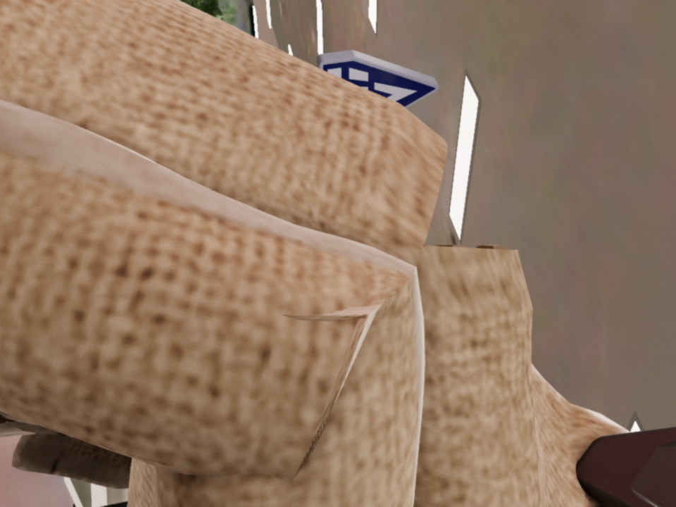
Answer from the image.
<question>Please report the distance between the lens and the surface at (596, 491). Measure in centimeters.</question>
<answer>It's 18.0cm away.</answer>
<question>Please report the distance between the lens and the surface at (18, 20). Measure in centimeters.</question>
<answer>It's 11.9cm away.</answer>
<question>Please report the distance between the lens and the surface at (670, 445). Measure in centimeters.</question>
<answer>It's 18.3cm away.</answer>
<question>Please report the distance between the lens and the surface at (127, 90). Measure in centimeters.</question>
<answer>It's 12.2cm away.</answer>
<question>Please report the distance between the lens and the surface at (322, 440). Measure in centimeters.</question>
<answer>It's 9.3cm away.</answer>
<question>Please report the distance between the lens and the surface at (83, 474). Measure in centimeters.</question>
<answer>It's 26.1cm away.</answer>
